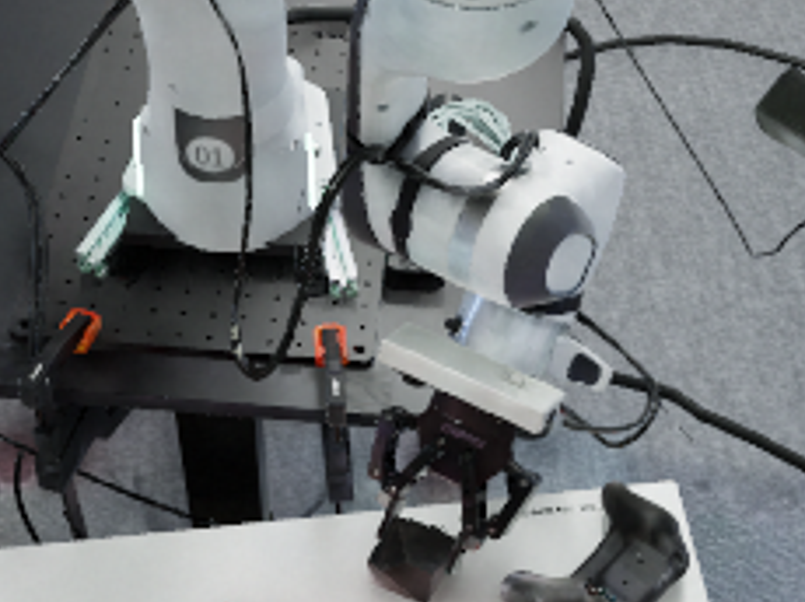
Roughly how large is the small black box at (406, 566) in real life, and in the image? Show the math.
Actual size: about 5.9 cm
Endpoints: (395, 594), (423, 525)
Size in the image = sqrt((423 - 395)^2 + (594 - 525)^2) = 74 px
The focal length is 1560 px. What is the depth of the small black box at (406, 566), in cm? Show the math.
Depth = focal length * actual size / size in the image = 1560 * 5.9 / 74 = 124.4 cm
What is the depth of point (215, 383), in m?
1.309
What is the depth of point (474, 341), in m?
1.185
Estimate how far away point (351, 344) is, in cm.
133.6
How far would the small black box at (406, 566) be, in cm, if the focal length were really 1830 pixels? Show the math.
Depth = focal length * actual size / size in the image = 1830 * 5.9 / 74 = 145.9 cm
